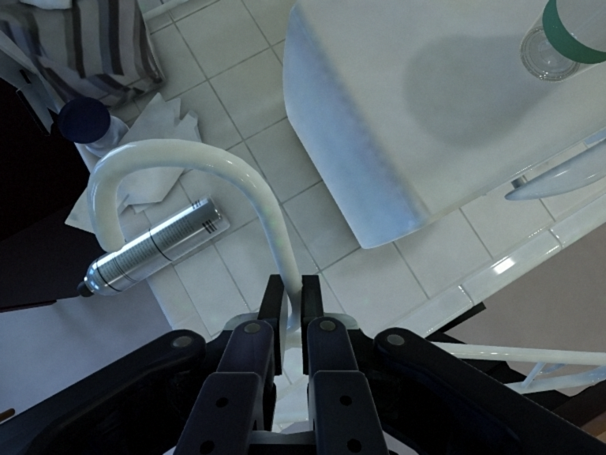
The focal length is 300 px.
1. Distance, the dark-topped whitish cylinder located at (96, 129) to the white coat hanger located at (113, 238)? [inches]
14.3 in or so.
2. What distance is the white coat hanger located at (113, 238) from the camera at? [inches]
3.8 in or so.
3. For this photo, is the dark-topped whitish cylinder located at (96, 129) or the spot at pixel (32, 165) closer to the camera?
The dark-topped whitish cylinder located at (96, 129) is closer to the camera.
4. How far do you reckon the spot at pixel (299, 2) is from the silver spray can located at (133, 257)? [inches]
12.9 in or so.
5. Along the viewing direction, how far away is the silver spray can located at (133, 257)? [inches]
14.8 in, roughly.
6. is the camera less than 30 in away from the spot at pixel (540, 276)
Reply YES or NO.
NO.
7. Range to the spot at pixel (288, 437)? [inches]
Approximately 2.4 in.
